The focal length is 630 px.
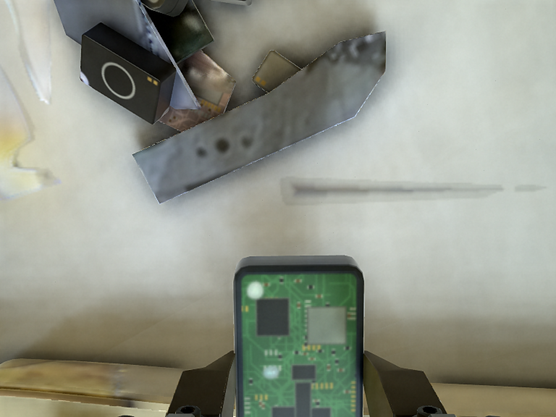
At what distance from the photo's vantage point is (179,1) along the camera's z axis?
0.236 m

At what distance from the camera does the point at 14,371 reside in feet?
0.871

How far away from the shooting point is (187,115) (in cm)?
25.7

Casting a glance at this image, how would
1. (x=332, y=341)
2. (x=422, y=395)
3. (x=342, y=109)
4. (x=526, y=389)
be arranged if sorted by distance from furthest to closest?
1. (x=526, y=389)
2. (x=342, y=109)
3. (x=332, y=341)
4. (x=422, y=395)

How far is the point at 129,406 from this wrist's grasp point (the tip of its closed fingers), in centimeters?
7.8

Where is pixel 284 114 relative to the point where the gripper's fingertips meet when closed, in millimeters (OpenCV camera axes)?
(-4, -82, 39)

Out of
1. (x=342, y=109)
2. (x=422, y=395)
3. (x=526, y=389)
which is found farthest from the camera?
(x=526, y=389)

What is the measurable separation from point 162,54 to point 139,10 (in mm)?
18

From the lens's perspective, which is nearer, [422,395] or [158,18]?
[422,395]

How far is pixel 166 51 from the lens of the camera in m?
0.239

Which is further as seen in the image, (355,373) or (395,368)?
(355,373)

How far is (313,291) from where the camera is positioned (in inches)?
7.50

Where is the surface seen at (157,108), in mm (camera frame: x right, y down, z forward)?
(-46, -38, 243)

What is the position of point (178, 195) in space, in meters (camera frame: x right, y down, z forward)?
(-0.040, -0.005, 0.255)

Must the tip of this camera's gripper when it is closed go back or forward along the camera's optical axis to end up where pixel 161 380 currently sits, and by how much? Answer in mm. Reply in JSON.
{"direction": "forward", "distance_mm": 59}

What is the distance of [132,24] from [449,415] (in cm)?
18.0

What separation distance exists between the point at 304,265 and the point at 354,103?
0.077 metres

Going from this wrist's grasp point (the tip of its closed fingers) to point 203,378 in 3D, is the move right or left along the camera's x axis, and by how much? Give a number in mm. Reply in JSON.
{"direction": "left", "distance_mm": 26}

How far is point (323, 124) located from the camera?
0.241m

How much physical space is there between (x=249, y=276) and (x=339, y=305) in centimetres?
2.8

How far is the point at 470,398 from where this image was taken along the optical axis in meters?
0.250

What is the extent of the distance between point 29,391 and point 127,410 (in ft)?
0.168

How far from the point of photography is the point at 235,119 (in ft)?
0.803

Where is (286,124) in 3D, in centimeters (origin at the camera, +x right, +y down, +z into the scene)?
(0.3, -3.2, 24.3)

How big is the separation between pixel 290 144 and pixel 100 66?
0.257 ft

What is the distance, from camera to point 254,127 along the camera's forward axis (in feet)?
0.802

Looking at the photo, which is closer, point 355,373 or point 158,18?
point 355,373
